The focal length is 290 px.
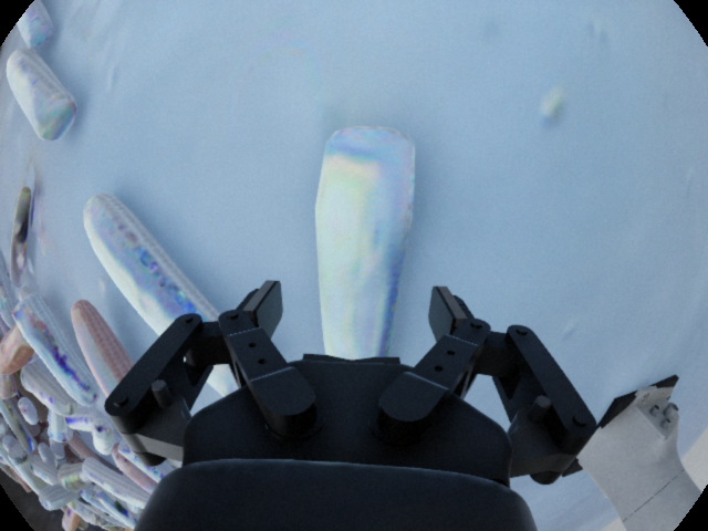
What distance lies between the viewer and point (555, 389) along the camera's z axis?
6.5 centimetres

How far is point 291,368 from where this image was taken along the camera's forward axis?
0.068m

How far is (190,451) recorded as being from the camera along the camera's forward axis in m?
0.048

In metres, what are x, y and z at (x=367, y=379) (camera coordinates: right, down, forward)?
(0.004, 0.032, 0.077)

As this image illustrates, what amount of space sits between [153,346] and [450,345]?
100 millimetres

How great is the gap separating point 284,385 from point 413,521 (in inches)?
1.87

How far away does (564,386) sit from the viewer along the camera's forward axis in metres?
0.065

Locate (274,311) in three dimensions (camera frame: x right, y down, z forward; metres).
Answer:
(-0.040, 0.023, 0.138)

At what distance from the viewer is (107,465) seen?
296 millimetres

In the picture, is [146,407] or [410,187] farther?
[410,187]

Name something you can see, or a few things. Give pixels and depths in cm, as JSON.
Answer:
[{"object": "loose pink cob", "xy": [100, 353], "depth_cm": 17.0}, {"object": "loose white cob", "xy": [353, 227], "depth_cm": 12.8}]

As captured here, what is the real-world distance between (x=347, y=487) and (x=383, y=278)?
12.0 centimetres

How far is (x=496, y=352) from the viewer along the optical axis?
0.097 m

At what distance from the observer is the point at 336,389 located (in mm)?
73

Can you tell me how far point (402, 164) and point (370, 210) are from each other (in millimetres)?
26

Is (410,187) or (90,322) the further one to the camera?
(90,322)

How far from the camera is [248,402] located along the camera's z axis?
0.215 feet

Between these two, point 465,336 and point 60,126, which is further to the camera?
point 60,126
